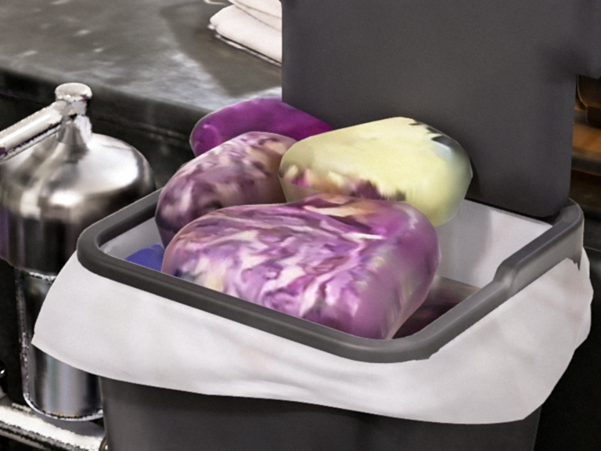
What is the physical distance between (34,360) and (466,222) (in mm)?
240

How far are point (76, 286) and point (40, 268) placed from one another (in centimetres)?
12.8

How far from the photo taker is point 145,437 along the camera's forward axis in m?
1.03

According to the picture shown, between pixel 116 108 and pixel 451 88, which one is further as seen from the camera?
pixel 116 108

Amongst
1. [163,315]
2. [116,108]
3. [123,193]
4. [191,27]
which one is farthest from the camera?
[191,27]

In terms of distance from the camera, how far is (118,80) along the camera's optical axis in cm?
121.6

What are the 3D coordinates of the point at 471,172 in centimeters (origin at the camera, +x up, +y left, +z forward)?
(2.4, -7.8, 106.2)

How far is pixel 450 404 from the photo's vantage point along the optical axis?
0.96 meters

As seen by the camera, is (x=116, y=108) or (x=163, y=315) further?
(x=116, y=108)

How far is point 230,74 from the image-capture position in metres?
1.23

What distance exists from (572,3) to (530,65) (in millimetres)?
38

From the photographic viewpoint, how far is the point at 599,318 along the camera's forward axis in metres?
1.10

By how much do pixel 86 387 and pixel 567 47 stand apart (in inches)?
12.55

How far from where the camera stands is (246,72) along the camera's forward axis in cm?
123.1

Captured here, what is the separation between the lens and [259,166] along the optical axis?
1.06 meters

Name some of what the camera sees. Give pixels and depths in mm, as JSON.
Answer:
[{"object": "white plastic bag", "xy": [108, 337], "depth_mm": 998}, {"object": "pale yellow cabbage chunk", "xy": [430, 184], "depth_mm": 1038}]

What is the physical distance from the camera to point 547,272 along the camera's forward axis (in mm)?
1016

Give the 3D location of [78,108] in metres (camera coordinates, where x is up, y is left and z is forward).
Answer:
(0.057, 0.108, 1.131)
